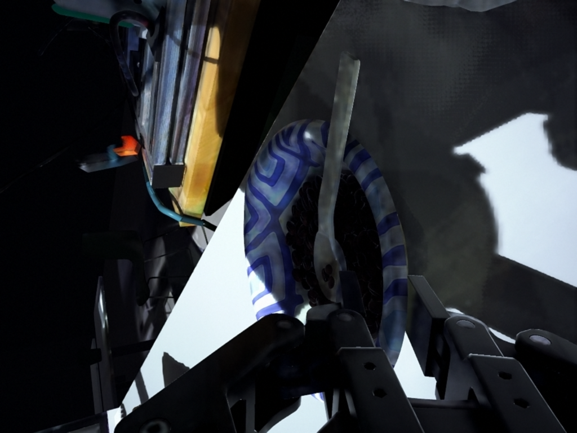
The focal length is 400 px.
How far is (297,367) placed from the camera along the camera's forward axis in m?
0.118

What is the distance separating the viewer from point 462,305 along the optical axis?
175mm

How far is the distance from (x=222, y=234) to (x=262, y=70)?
17.6 cm

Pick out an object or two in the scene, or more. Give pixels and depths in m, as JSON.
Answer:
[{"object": "spoon", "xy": [327, 252], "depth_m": 0.247}]

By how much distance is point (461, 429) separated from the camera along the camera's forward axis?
0.085 meters

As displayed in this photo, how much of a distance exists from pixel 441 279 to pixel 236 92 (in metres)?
0.330

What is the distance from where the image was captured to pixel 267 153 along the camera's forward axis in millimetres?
243

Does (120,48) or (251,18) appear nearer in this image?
(251,18)

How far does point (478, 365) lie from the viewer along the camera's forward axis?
9.5 centimetres

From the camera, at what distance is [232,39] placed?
0.386 metres

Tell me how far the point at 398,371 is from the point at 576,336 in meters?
0.095

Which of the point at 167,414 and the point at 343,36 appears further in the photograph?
the point at 343,36

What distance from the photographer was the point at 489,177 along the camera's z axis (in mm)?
160

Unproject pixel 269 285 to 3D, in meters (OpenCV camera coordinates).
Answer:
(-0.013, 0.047, 0.275)

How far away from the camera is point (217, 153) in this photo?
48.9 centimetres

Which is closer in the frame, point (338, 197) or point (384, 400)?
point (384, 400)

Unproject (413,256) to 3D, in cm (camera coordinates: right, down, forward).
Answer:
(6.1, 1.9, 19.7)

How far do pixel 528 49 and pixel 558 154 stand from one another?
0.039 m
